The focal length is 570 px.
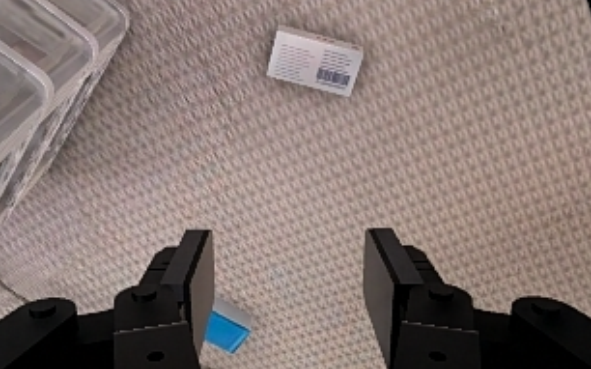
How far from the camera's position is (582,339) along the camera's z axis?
100 mm

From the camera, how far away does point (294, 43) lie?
355 mm

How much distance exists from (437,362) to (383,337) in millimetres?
51

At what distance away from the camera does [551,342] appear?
10.0 centimetres

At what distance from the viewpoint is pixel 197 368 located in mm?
82

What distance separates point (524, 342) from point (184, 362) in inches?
2.47

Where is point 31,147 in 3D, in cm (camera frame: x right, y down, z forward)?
(-15.9, -2.2, 33.7)

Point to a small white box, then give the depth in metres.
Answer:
(327, 62), 0.360 metres

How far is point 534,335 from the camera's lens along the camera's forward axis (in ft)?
0.342

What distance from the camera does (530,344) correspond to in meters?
0.105

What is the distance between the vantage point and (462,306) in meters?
0.111

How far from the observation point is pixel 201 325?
0.449 ft

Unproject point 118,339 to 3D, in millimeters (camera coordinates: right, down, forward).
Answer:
(-28, 24, 89)
